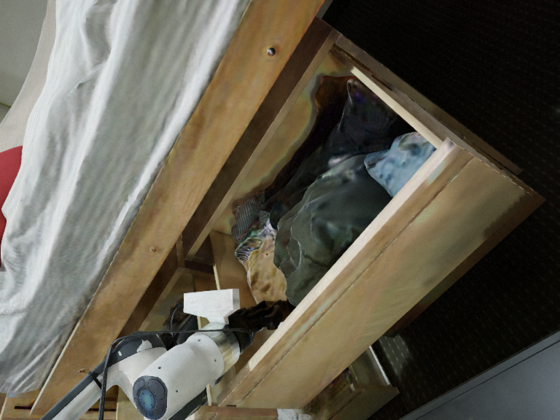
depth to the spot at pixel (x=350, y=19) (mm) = 2175
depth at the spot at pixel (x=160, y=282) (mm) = 1119
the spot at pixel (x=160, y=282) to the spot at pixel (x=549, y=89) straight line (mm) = 1276
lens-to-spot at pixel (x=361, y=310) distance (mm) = 642
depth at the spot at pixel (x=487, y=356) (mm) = 1060
